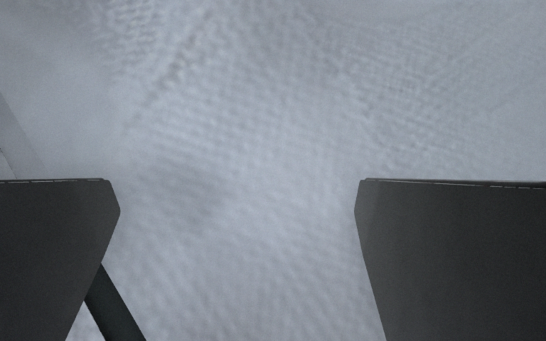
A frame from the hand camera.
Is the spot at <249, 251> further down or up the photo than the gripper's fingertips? down
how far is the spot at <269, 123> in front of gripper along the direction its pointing 1.7 inches
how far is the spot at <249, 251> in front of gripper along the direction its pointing 0.3 inches
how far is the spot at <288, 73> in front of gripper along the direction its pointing 2.2 inches
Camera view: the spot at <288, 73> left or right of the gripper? right
